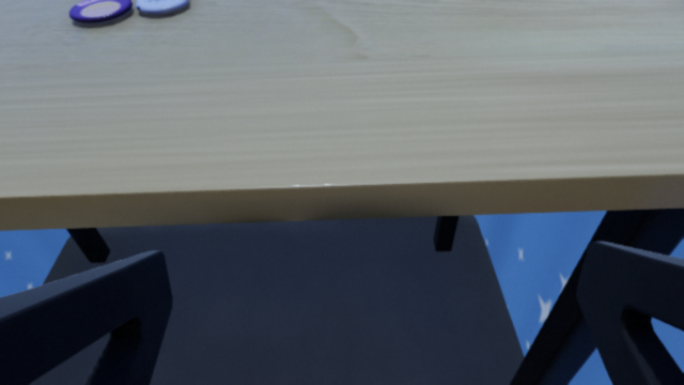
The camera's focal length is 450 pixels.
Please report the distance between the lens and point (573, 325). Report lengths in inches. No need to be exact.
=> about 17 inches
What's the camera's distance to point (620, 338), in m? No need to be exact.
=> about 0.08 metres
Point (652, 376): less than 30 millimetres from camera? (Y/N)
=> N
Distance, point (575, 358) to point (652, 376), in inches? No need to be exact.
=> about 18 inches
